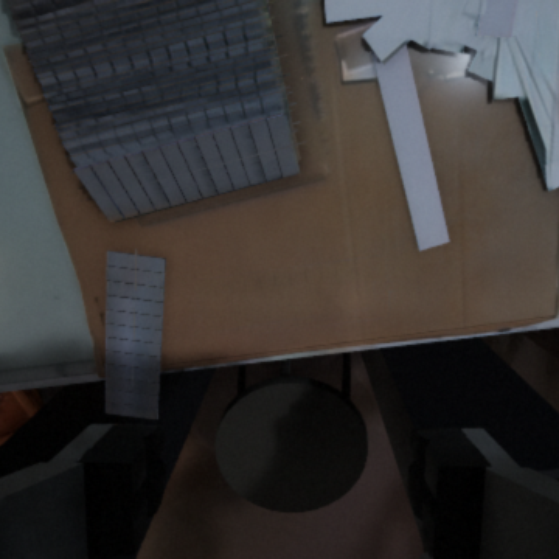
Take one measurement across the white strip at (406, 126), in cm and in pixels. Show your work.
Physical size ≈ 11.9 cm
Edges: (391, 59), (434, 246)
Apparent size = √((434 − 391)² + (246 − 59)²) = 192 px
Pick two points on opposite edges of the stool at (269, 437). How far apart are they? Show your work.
Physical size ≈ 27.3 cm
Edges: (214, 444), (366, 427)
Apparent size = √((366 − 214)² + (444 − 427)²) = 153 px
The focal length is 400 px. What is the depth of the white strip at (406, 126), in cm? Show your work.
Depth = focal length × physical size / apparent size = 400 × 11.9 / 192 = 24.8 cm
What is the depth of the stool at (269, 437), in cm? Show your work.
Depth = focal length × physical size / apparent size = 400 × 27.3 / 153 = 71.4 cm
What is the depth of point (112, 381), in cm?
29.8
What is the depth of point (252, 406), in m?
0.699
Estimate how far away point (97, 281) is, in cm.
28.0
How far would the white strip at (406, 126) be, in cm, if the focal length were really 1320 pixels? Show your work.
Depth = focal length × physical size / apparent size = 1320 × 11.9 / 192 = 81.8 cm
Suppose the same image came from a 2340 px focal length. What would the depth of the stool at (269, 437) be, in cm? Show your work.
Depth = focal length × physical size / apparent size = 2340 × 27.3 / 153 = 417.5 cm
